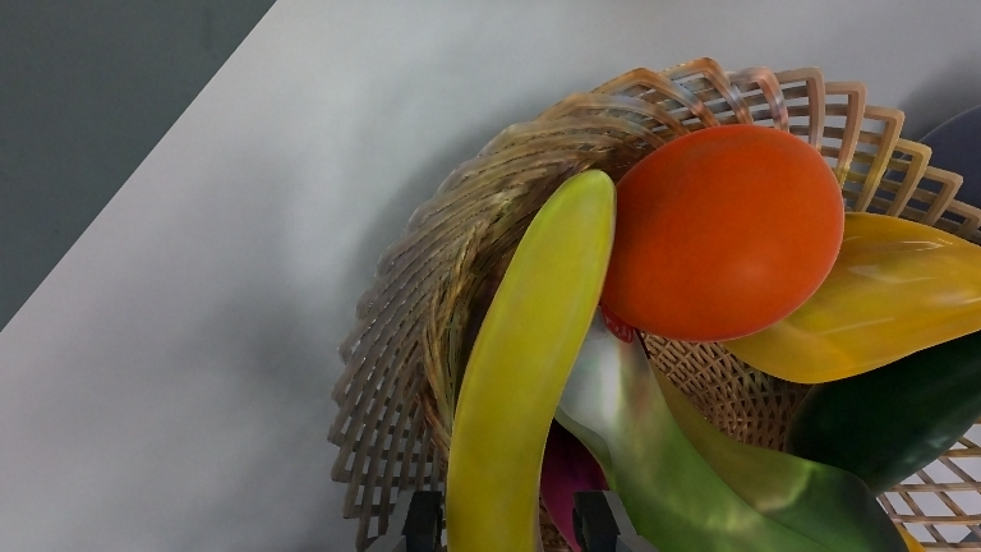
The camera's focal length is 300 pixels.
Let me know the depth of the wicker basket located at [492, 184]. 4.0 inches
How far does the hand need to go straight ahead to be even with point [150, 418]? 1.4 inches
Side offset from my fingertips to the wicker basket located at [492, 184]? 0.2 inches to the left
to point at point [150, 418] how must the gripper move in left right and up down 6.7 inches to the left, then 0.3 inches up
